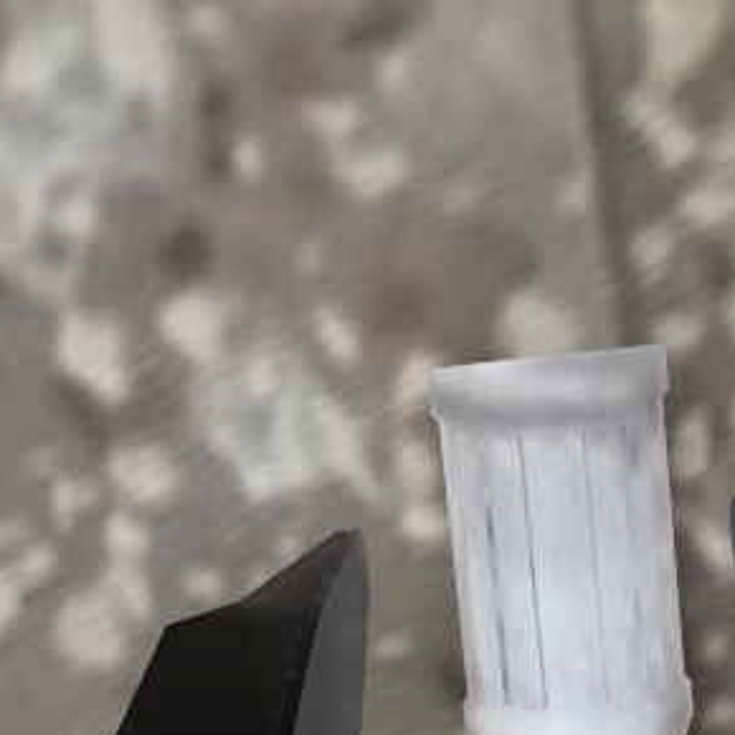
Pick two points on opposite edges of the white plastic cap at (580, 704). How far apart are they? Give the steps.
Physical size ≈ 2.6 cm
Edge pixels: (464, 715), (691, 694)
Apparent size = √((691 − 464)² + (715 − 694)²) = 228 px
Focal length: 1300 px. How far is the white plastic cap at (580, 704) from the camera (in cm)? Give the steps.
Depth = focal length × physical size / apparent size = 1300 × 2.6 / 228 = 14.8 cm
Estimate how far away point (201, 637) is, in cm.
10.1
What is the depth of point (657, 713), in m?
0.145
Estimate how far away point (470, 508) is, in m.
0.143
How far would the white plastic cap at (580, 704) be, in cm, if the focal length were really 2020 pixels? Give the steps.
Depth = focal length × physical size / apparent size = 2020 × 2.6 / 228 = 23.0 cm
